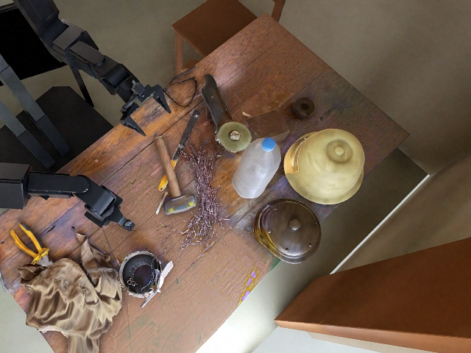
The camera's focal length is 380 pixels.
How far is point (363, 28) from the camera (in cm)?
181.2
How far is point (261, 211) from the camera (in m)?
1.170
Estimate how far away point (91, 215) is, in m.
1.094
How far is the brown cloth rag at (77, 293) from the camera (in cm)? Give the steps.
True size ~ 25.5 cm
Edge pixels: (29, 302), (120, 287)
Apparent size = sqrt((120 - 29)**2 + (302 - 287)**2) = 92 px
Depth = focal length * true size / apparent size = 380 * 25.5 / 92 = 105.3 cm
